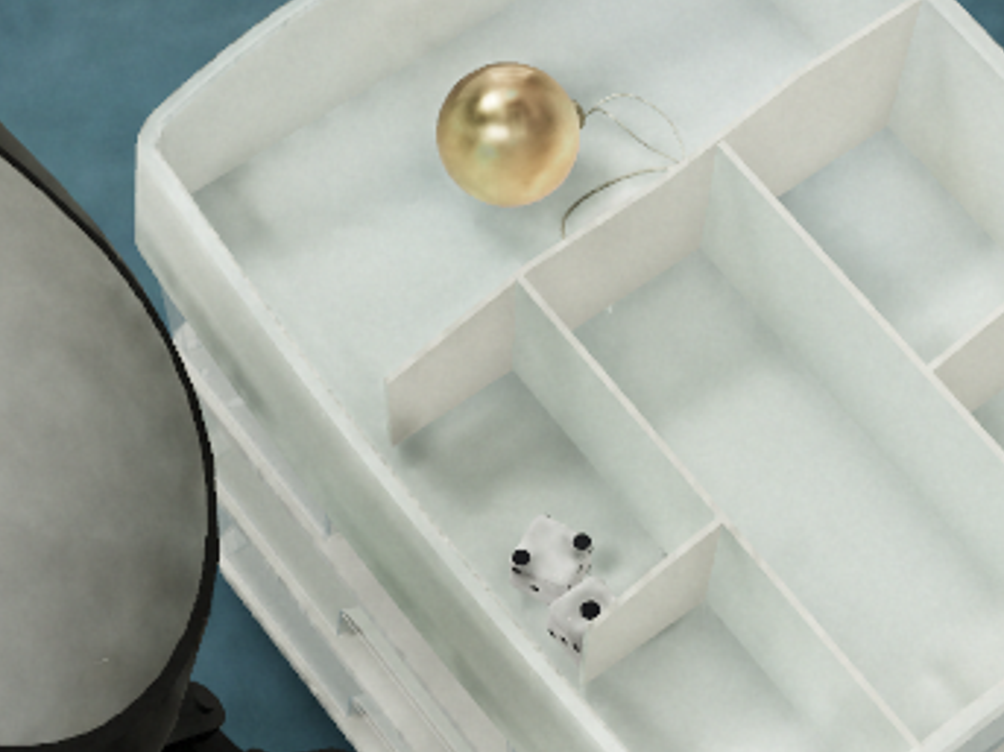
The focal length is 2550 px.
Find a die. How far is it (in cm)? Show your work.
Position in the image: (554, 563)
Edge pixels: (531, 596), (569, 527)
Size in pixels = √((569 − 531)² + (596 − 527)²) = 79 px
Real size ≈ 1.7 cm
Depth = focal length × real size / size in pixels = 2550 × 1.7 / 79 = 54.9 cm
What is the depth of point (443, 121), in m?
0.550
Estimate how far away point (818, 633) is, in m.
0.488
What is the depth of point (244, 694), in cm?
71.5
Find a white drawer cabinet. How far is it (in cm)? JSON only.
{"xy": [996, 367], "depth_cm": 54.0}
